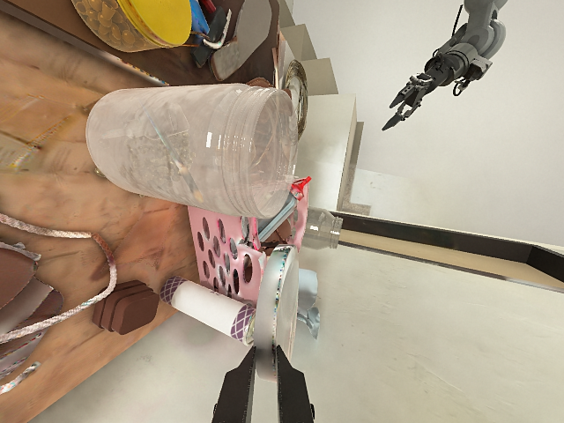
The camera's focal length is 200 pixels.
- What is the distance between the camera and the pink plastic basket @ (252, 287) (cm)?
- About 31.2 cm.
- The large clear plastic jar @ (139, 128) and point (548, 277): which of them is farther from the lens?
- Probably point (548, 277).
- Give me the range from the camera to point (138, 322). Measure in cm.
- Point (138, 322) sits about 23.8 cm away.
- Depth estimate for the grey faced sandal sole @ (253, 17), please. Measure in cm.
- Depth: 35.5 cm.
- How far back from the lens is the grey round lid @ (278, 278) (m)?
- Around 0.139 m.
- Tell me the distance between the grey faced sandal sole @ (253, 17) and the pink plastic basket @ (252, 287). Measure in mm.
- roughly 472 mm
